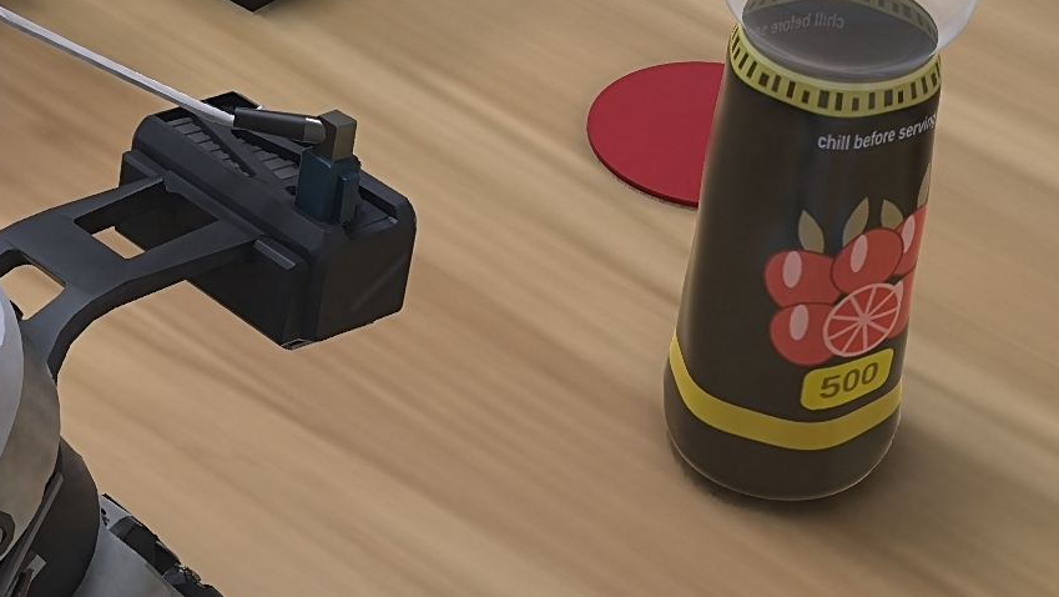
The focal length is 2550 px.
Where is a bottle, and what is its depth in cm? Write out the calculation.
Pixel: (840, 44)
Endpoints: (706, 150), (930, 181)
Size in the image = √((930 - 706)² + (181 - 150)²) = 226 px
Actual size ≈ 6.4 cm
Depth = focal length × actual size / size in the image = 2550 × 6.4 / 226 = 72.2 cm
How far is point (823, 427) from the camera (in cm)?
75.9
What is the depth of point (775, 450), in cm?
76.4
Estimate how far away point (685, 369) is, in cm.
77.3
